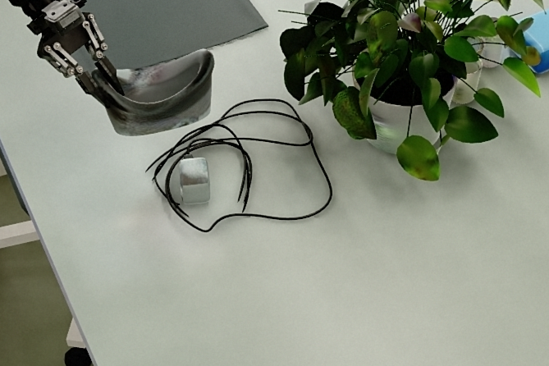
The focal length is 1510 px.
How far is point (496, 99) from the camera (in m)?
2.257
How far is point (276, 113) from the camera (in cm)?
243.0
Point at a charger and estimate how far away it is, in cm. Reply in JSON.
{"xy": [193, 192], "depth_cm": 226.8}
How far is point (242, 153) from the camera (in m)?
2.352
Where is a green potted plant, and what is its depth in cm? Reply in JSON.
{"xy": [388, 112], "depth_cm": 228.1}
